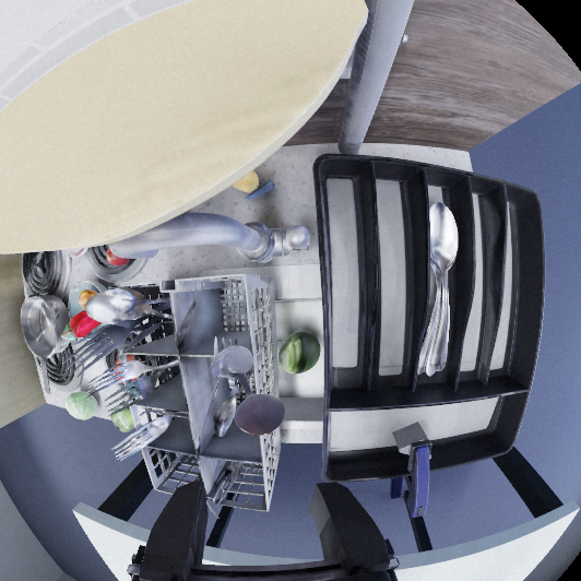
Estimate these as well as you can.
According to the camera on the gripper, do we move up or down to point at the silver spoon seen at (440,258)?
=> Up.
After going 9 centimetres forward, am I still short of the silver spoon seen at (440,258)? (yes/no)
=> Yes.
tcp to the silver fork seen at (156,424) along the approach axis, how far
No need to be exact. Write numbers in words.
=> Sixteen centimetres.
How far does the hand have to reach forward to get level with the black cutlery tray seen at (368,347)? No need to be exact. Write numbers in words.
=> Twenty centimetres.
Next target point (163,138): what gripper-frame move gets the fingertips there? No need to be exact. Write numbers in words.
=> Four centimetres to the left, then sixteen centimetres up, then two centimetres forward.
